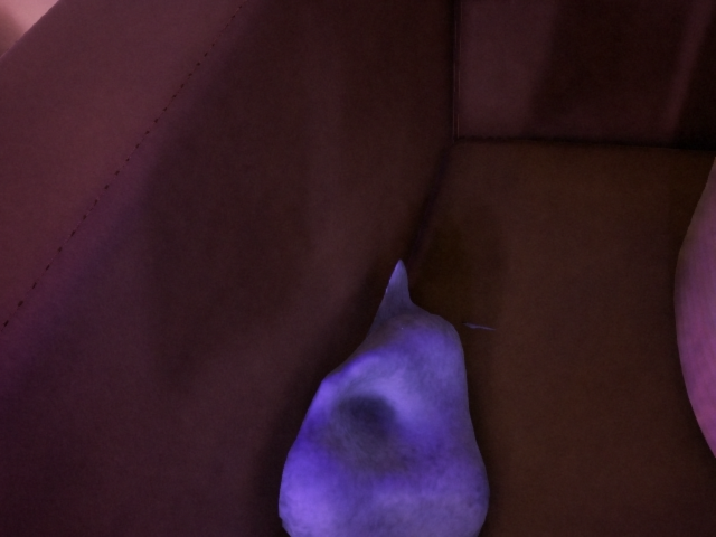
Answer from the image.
Tell me if the crumpled blue rag located at column 371, row 461 is nearer to the camera than 40 centimetres. Return JSON.
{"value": true}

Tell me if the point at column 581, row 21 is nearer to the camera than 20 centimetres. Return JSON.
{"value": false}

Tell me if the point at column 331, row 31 is nearer to the camera than 50 centimetres. Return JSON.
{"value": true}

Tell me if the point at column 281, row 92 is nearer to the camera than 40 centimetres. Return JSON.
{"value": true}

Tell me if the point at column 297, row 503 is nearer to the camera than 12 centimetres. Return JSON.
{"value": false}

Tell me if the point at column 132, row 157 is nearer to the camera than 30 centimetres. Return JSON.
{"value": true}

